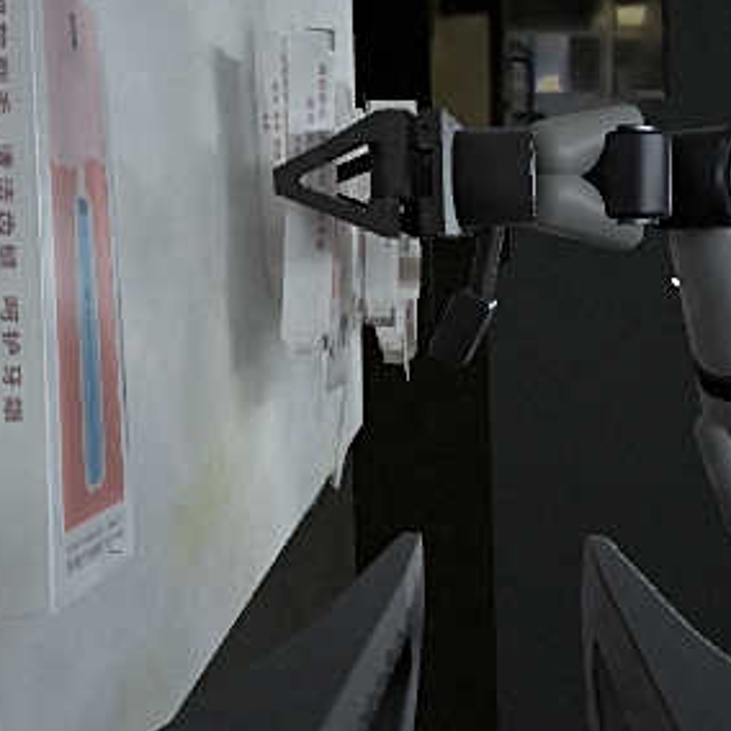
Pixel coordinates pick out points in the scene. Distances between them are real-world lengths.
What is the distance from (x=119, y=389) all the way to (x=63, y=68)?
9.2 cm

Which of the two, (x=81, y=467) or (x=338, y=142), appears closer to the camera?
(x=81, y=467)

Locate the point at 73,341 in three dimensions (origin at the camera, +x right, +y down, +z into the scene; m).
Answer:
(-0.074, -0.008, 0.211)

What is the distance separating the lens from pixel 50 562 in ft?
0.657

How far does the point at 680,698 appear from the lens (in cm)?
6.0

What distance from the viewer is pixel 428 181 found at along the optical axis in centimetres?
46.0

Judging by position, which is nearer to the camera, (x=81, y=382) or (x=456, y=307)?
(x=81, y=382)

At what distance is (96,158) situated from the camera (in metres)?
0.229

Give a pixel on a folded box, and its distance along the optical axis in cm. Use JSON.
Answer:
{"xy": [27, 27], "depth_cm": 19.3}

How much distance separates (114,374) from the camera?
237 millimetres

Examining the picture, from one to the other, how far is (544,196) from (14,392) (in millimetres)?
287

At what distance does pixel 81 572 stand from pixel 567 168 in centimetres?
30.7

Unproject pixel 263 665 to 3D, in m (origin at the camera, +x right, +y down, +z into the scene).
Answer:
(-0.009, 0.028, 0.072)

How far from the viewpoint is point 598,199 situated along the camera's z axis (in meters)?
0.402

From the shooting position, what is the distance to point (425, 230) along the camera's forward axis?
385 millimetres

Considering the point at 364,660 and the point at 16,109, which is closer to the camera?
the point at 364,660

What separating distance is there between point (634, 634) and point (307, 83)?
398mm

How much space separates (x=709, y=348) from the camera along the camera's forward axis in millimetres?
492
